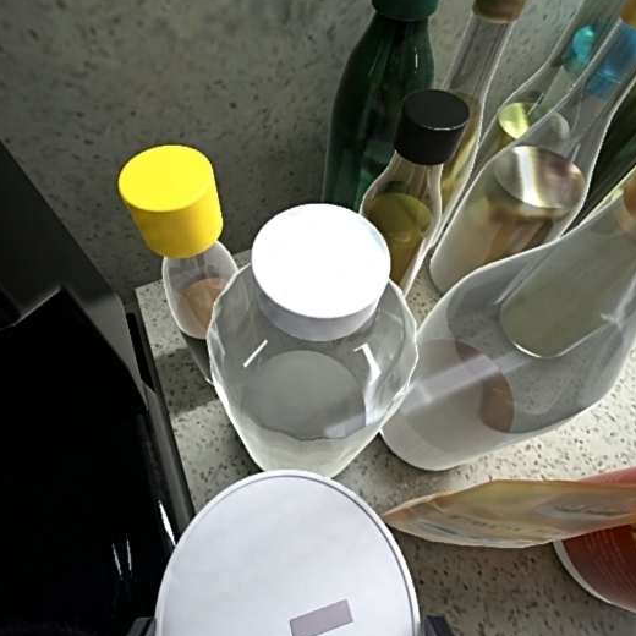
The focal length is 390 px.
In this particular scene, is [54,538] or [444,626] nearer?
[444,626]

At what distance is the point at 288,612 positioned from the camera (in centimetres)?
13.6

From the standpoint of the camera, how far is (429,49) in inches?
7.98

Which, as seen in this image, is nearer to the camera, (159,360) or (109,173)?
(109,173)

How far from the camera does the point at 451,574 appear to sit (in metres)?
0.269

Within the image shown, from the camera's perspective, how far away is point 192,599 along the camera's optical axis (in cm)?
13.5

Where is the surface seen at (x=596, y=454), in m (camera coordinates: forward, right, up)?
(0.309, 0.196, -0.095)

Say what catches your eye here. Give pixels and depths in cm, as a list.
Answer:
- canister (289,576): 14.0 cm
- bottle (547,165): 23.5 cm

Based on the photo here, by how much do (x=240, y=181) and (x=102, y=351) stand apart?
6.31 inches

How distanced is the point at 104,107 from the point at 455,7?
232 millimetres

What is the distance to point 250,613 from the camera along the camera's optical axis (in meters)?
0.135

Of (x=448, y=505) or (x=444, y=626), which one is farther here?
(x=448, y=505)

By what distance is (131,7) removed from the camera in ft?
0.558

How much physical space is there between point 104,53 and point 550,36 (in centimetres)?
33.4

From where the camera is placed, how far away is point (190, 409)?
0.299 m

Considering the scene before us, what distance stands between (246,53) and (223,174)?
0.086 metres

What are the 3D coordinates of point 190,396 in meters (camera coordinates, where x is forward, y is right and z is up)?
(0.303, -0.101, -0.059)

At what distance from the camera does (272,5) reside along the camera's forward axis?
19.8cm
